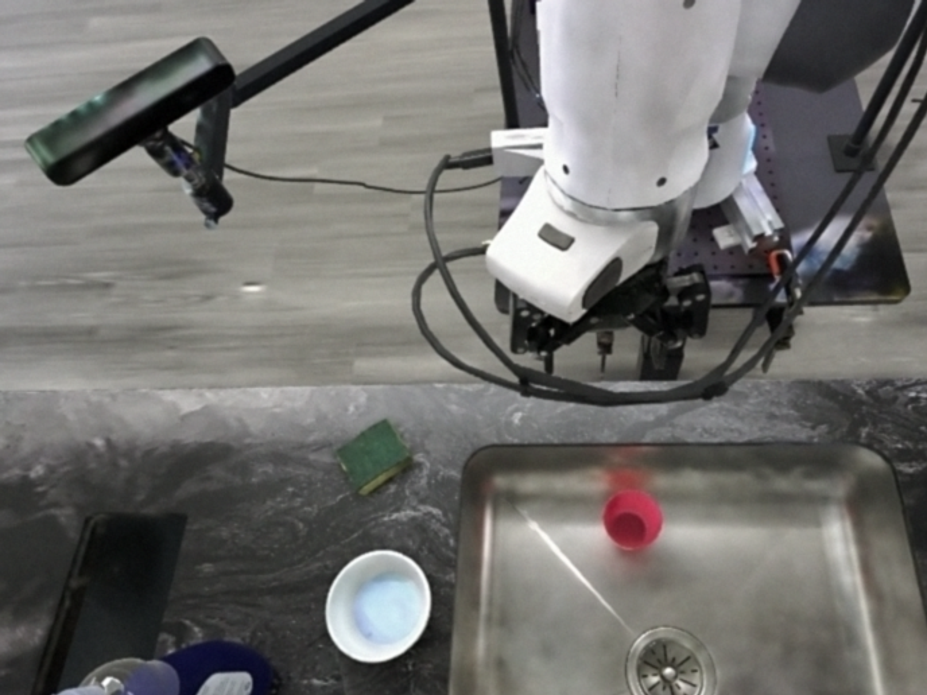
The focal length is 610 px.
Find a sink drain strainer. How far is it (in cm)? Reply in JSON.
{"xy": [666, 672], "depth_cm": 80.7}
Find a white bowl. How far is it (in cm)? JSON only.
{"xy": [396, 608], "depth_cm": 71.2}
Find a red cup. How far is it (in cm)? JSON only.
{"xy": [633, 508], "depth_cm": 87.3}
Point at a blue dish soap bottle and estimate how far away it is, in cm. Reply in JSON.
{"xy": [138, 694], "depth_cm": 49.7}
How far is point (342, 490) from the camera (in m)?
0.792
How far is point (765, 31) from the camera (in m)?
0.301
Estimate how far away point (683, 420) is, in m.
0.783
